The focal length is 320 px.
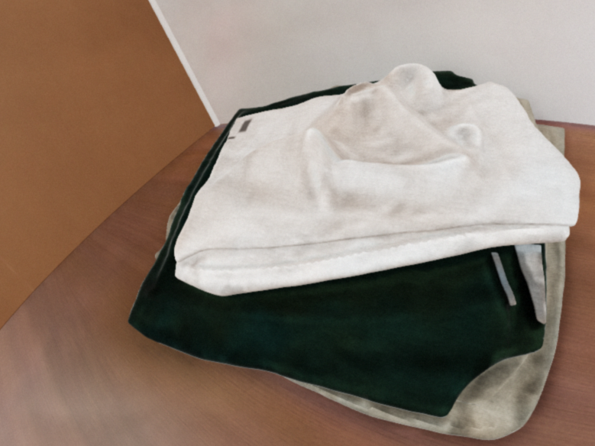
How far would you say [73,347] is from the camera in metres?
0.235

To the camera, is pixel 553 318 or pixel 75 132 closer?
pixel 553 318

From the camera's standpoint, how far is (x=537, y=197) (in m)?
0.119

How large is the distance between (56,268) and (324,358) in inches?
16.36

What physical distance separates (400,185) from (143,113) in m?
0.418

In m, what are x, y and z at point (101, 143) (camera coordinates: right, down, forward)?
(-0.273, -0.109, 0.383)

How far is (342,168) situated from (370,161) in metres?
0.029

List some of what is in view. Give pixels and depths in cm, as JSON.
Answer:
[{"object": "white folded clothes", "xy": [264, 219], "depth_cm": 17.6}]

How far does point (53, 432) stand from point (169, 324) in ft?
0.491

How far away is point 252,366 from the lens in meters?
0.154

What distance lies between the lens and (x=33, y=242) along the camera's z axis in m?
0.330

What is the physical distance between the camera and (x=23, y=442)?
0.159 m

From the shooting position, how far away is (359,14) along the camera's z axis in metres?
0.275

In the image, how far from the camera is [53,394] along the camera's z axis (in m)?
0.196

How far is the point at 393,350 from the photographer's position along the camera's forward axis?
126mm

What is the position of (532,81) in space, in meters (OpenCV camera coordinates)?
(0.225, -0.126, 0.226)

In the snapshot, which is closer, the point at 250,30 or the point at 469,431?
the point at 469,431

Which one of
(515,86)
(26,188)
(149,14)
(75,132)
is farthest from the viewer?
(149,14)
